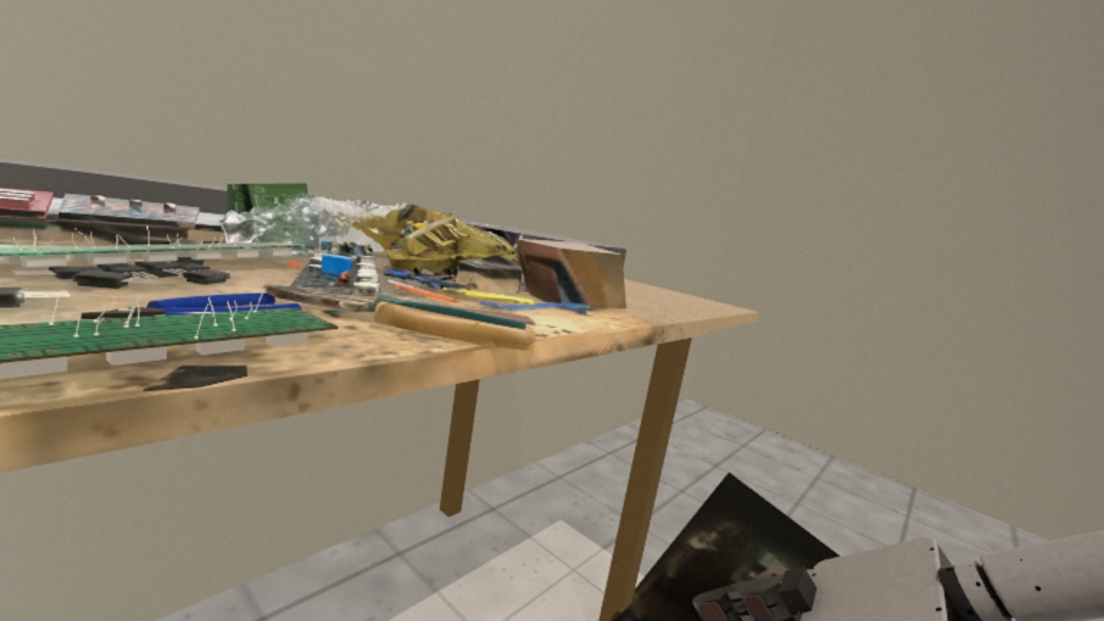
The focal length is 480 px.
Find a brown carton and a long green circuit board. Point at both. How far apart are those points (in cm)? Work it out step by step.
Brown carton: at (600, 273), depth ~ 54.9 cm
Long green circuit board: at (278, 325), depth ~ 28.7 cm
Offset in the image plane ~ 22.4 cm
Depth offset = 54.9 - 28.7 = 26.2 cm
Distance = sqrt(offset in the image plane**2 + depth offset**2) = sqrt(22.4**2 + 26.2**2) = 34.5 cm
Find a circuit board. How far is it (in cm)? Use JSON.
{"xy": [174, 213], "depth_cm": 54.2}
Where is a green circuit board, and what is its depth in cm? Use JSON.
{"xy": [115, 253], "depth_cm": 37.4}
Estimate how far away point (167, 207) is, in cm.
53.6
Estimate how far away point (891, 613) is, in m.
0.41
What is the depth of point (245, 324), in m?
0.28
